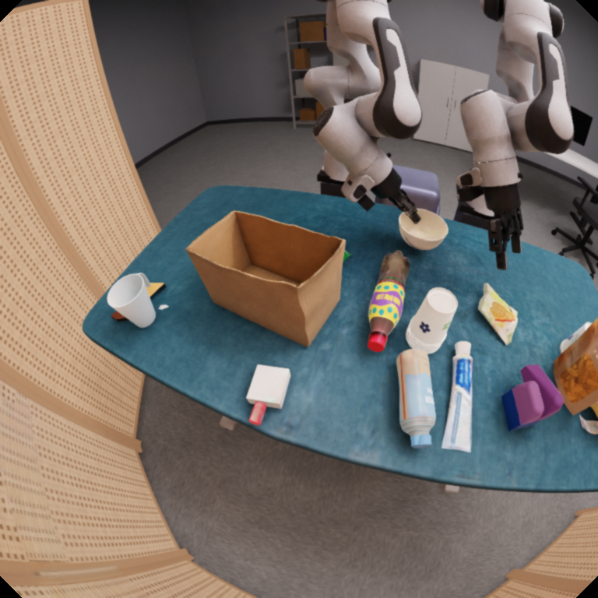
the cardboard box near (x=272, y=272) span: 11.7 inches
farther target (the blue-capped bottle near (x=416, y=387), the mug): The mug
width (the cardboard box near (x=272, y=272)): 8.0 inches
